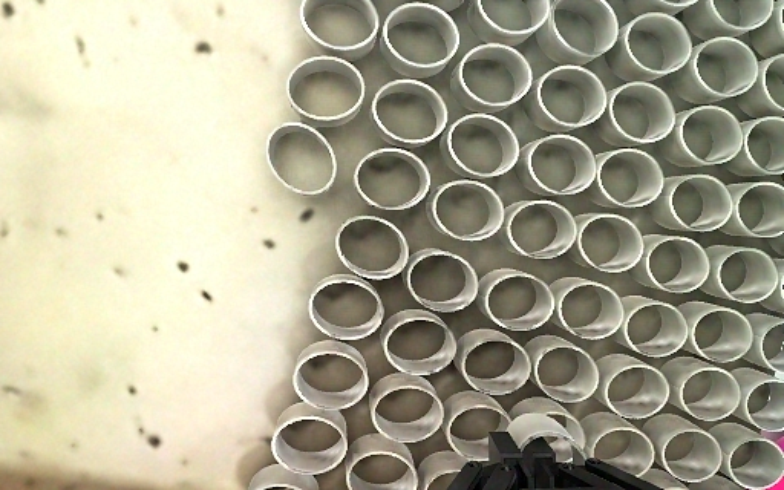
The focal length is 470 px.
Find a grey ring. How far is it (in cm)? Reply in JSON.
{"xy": [280, 127], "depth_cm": 20.5}
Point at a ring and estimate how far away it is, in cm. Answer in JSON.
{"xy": [310, 6], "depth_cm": 21.3}
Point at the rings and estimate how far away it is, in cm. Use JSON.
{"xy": [749, 86], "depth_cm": 22.9}
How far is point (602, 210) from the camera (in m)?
0.244
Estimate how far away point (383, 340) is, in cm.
22.0
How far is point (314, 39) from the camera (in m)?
0.204
